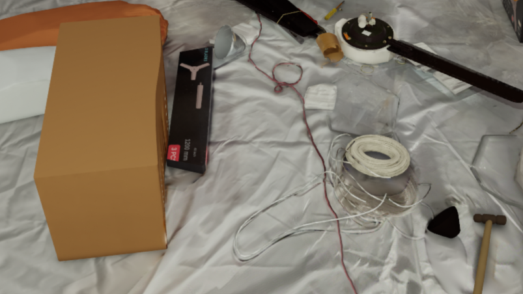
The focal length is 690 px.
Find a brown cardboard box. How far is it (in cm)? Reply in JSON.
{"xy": [123, 106], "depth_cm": 184.5}
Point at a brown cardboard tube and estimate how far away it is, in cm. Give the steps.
Pixel: (334, 53)
Edge pixels: (323, 33), (337, 61)
Size in the image = √((337 - 323)² + (61 - 33)²) = 31 px
Physical size ≈ 11.6 cm
Distance = focal length · physical size / size in the image = 690 · 11.6 / 31 = 258.2 cm
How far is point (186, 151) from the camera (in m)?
2.14
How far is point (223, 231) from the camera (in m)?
1.97
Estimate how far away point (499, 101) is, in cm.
236.5
